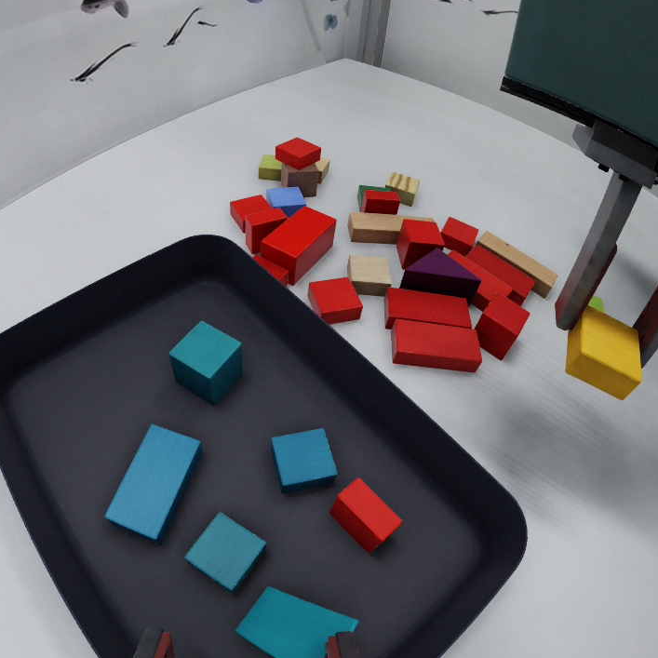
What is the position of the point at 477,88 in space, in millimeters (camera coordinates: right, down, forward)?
(286, -440, 723)

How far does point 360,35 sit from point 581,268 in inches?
31.15

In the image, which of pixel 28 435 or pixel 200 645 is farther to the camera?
pixel 28 435

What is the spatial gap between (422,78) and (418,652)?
34.85 inches

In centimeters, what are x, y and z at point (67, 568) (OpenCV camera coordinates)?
(-11.7, 11.1, 16.1)

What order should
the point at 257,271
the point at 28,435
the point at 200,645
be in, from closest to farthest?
the point at 200,645
the point at 28,435
the point at 257,271

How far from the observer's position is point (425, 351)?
282 millimetres

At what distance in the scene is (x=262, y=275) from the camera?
0.278 meters

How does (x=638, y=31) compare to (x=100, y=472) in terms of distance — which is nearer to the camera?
(x=638, y=31)

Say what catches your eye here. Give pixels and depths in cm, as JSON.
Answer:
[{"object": "purple triangle block", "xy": [420, 275], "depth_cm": 31.1}, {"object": "teal cube", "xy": [205, 351], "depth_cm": 23.8}, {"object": "yellow block", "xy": [617, 366], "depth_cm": 14.6}, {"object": "long red block", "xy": [307, 236], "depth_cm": 31.9}, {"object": "red rectangular block", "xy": [422, 306], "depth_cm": 30.8}]

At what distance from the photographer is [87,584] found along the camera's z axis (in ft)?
0.549

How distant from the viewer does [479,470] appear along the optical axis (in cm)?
20.7

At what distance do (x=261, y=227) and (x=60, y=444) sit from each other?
0.674 feet

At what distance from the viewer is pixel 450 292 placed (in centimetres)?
32.2

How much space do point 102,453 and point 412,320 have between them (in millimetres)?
211

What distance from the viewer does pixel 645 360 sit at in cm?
15.7

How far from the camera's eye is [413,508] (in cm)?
22.6

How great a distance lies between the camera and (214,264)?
306mm
